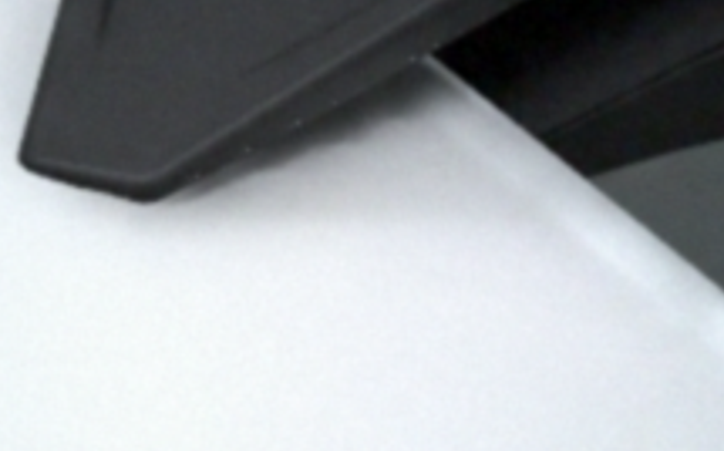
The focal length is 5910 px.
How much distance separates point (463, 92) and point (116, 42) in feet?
0.117

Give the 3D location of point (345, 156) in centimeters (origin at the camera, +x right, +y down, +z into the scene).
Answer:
(-0.1, -0.6, 51.1)

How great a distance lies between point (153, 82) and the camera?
0.500m

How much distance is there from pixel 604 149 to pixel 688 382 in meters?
0.044

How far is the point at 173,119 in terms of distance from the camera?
498 mm

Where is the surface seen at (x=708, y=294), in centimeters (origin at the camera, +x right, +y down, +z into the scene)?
(3.0, 0.6, 50.7)

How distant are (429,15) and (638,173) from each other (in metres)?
0.229

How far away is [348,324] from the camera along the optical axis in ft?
1.614

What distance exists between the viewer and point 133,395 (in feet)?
1.561

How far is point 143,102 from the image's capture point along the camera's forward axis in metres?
0.499

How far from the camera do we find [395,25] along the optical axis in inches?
19.78

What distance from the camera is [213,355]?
0.483 metres

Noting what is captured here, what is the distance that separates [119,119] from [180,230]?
0.011 meters

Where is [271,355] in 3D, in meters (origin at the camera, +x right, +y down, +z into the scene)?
(-0.007, 0.011, 0.486)

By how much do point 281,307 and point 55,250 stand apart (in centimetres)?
1.9

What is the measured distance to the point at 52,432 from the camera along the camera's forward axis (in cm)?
46.9

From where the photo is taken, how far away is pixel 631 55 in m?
0.536

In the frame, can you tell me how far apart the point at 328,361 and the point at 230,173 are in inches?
0.98
